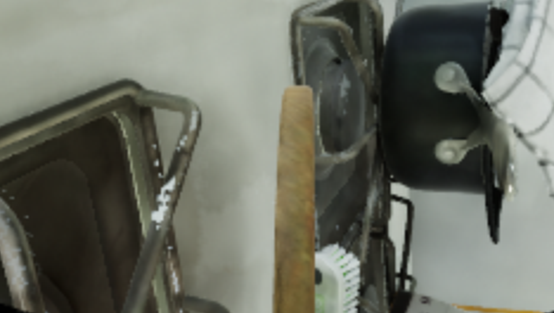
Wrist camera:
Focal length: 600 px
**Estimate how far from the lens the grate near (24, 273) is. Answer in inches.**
Approximately 6 inches

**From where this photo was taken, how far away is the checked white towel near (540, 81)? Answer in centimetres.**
Approximately 40 centimetres

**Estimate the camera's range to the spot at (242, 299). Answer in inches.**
Approximately 14 inches

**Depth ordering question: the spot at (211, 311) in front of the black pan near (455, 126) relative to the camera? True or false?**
True

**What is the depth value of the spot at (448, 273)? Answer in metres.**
Approximately 0.79 metres

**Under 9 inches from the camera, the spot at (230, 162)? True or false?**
False

